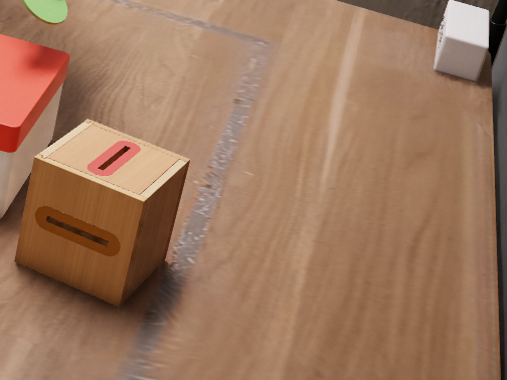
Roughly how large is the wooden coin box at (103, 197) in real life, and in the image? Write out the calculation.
Actual size ≈ 11.8 cm
Opposite edges: (69, 285), (128, 135)
Size in pixels = √((128 - 69)² + (285 - 135)²) = 161 px
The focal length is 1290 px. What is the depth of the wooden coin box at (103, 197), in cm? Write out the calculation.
Depth = focal length × actual size / size in pixels = 1290 × 11.8 / 161 = 94.5 cm
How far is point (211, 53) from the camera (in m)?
1.363
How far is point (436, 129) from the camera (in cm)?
132.0
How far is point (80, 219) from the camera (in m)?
0.891
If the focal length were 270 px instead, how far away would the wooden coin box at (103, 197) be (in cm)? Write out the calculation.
Depth = focal length × actual size / size in pixels = 270 × 11.8 / 161 = 19.8 cm
